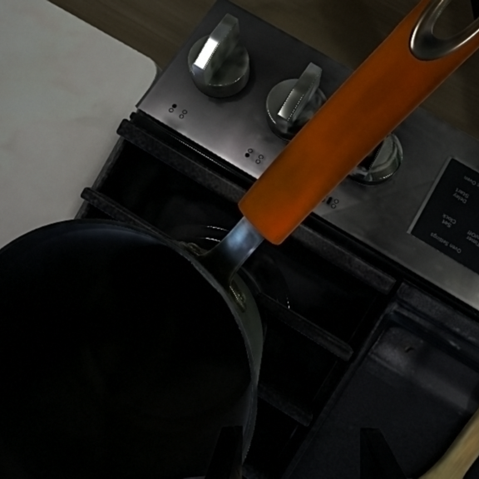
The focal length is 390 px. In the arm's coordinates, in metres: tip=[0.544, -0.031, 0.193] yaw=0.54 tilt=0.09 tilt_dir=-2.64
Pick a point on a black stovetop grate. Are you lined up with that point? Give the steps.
Black stovetop grate: at (346, 352)
Spot straight below the gripper: (308, 323)
Gap right in the picture ≈ 0.029 m
Gap up in the picture ≈ -0.009 m
Picture right, in the arm's axes = (cos(yaw), sin(yaw)) = (cos(0.54), sin(0.54)) = (0.858, 0.514)
Picture up, in the arm's axes = (-sin(yaw), cos(yaw)) = (-0.514, 0.858)
Move = gap right × picture right + gap up × picture up = 0.029 × (0.858, 0.514) + (-0.009) × (-0.514, 0.858) = (0.030, 0.007) m
Target = tip + move = (0.544, -0.031) + (0.030, 0.007) = (0.574, -0.024) m
Distance to move = √(0.030² + 0.007²) = 0.031 m
Lined up (within 0.02 m)? 0.031 ≥ 0.02, so no
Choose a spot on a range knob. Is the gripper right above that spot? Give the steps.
Range knob: at (222, 66)
Spot straight below the gripper: (308, 323)
Gap right in the picture ≈ -0.072 m
Gap up in the picture ≈ 0.220 m
Picture right, in the arm's axes = (cos(yaw), sin(yaw)) = (cos(0.54), sin(0.54)) = (0.858, 0.514)
Picture up, in the arm's axes = (-sin(yaw), cos(yaw)) = (-0.514, 0.858)
Move = gap right × picture right + gap up × picture up = -0.072 × (0.858, 0.514) + 0.220 × (-0.514, 0.858) = (-0.175, 0.152) m
Target = tip + move = (0.544, -0.031) + (-0.175, 0.152) = (0.369, 0.121) m
Distance to move = √((-0.175)² + 0.152²) = 0.232 m
Lined up (within 0.02 m)? 0.232 ≥ 0.02, so no
